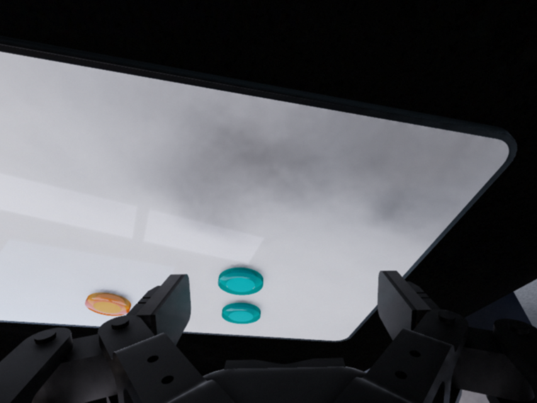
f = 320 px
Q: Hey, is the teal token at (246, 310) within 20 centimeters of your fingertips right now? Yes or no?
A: Yes
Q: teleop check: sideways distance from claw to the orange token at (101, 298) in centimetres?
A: left 12.1
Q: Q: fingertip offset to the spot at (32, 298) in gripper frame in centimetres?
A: left 17.6, then down 4.0, then forward 6.8
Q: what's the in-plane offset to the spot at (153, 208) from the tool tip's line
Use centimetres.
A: left 6.5, then up 3.5
